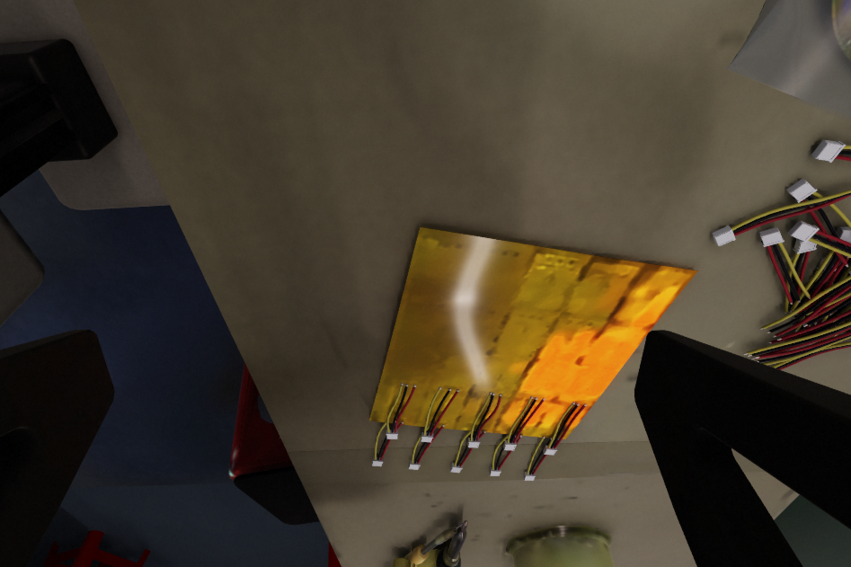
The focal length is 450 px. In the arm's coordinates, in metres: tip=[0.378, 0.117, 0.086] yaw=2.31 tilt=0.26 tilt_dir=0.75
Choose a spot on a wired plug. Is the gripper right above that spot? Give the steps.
Wired plug: pixel (842, 328)
Spot straight below the gripper: (395, 125)
Error right in the image: about 0.198 m
Error up in the image: about -0.094 m
Image right, in the arm's axes = (cos(yaw), sin(yaw)) = (cos(2.31), sin(2.31)) = (-0.674, 0.739)
Image up, in the arm's axes = (-sin(yaw), cos(yaw)) = (-0.739, -0.674)
Move = error right * image right + error up * image up = 0.198 * (-0.674, 0.739) + (-0.094) * (-0.739, -0.674) = (-0.064, 0.210) m
New position = tip + move = (0.378, 0.117) + (-0.064, 0.210) = (0.314, 0.327) m
Distance to move = sqrt((-0.064)^2 + 0.210^2) = 0.220 m
Lined up (within 0.02 m)? 0.220 >= 0.02, so no
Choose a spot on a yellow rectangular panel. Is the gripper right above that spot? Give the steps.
Yellow rectangular panel: pixel (475, 299)
Spot straight below the gripper: (395, 125)
Error right in the image: about 0.033 m
Error up in the image: about -0.081 m
Image right, in the arm's axes = (cos(yaw), sin(yaw)) = (cos(2.31), sin(2.31)) = (-0.674, 0.739)
Image up, in the arm's axes = (-sin(yaw), cos(yaw)) = (-0.739, -0.674)
Move = error right * image right + error up * image up = 0.033 * (-0.674, 0.739) + (-0.081) * (-0.739, -0.674) = (0.038, 0.079) m
New position = tip + move = (0.378, 0.117) + (0.038, 0.079) = (0.416, 0.196) m
Distance to move = sqrt(0.038^2 + 0.079^2) = 0.088 m
Lined up (within 0.02 m)? 0.088 >= 0.02, so no
